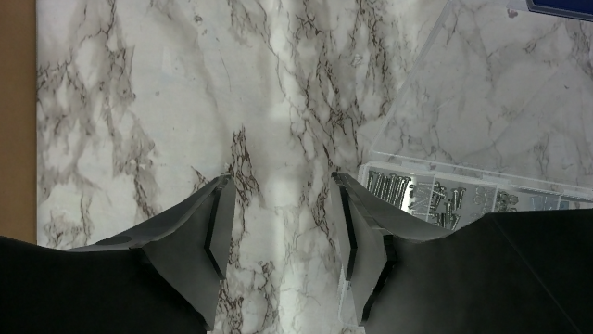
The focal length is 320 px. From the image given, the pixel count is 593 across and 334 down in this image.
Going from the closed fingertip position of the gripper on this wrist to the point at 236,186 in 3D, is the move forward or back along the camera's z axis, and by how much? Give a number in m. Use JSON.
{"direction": "forward", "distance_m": 0.140}

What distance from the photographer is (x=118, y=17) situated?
11.06 inches

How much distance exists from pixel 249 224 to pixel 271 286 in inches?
2.30

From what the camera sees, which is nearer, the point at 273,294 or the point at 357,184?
the point at 357,184

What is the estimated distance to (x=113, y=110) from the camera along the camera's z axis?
0.283 meters

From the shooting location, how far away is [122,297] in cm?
6.4

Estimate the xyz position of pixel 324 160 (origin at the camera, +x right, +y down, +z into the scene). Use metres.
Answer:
(0.025, -0.006, 0.282)

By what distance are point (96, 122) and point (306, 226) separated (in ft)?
0.689

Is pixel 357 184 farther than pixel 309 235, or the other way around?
pixel 309 235

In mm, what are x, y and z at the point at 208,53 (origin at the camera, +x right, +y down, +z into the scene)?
(-78, -101, 281)

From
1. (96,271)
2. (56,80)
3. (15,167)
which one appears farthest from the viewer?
(56,80)

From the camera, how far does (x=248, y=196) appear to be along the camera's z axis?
28.3cm

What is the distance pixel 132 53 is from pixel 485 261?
317 mm

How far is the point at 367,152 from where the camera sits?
281 mm

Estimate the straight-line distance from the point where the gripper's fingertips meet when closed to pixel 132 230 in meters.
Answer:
0.069

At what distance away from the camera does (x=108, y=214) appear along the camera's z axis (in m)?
0.285

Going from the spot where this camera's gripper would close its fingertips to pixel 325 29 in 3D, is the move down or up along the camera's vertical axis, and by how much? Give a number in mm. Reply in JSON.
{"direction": "up", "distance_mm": 125}

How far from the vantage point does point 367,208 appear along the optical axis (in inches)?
3.94

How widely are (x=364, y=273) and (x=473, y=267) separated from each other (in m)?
0.062

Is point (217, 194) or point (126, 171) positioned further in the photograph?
point (126, 171)

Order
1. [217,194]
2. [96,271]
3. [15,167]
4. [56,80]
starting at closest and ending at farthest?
[96,271]
[217,194]
[15,167]
[56,80]

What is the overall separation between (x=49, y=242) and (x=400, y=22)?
0.371 metres

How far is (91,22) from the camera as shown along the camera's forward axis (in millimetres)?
281

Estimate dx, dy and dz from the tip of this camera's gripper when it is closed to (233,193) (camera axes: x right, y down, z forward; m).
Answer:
(-0.022, 0.009, 0.006)

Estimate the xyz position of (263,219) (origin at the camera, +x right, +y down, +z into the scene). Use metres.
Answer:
(-0.030, 0.047, 0.283)

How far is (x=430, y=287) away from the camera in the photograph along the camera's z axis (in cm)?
5.6

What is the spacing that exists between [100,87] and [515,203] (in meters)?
0.380
